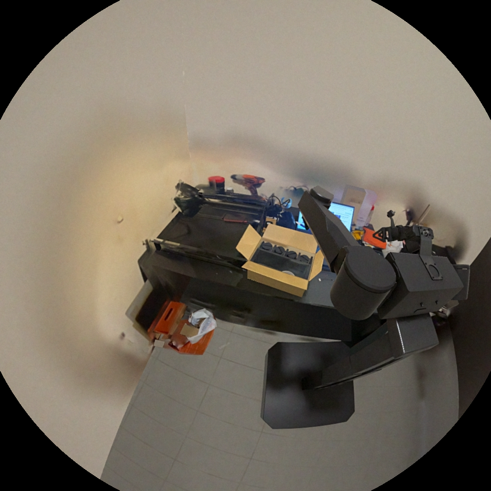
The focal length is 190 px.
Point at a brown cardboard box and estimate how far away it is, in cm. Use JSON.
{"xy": [260, 276], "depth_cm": 88.5}
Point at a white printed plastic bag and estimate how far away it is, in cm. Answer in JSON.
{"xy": [203, 317], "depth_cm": 120.7}
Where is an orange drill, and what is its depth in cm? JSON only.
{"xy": [251, 180], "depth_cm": 133.0}
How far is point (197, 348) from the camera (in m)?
1.28
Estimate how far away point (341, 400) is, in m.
0.82
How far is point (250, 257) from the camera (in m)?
0.86
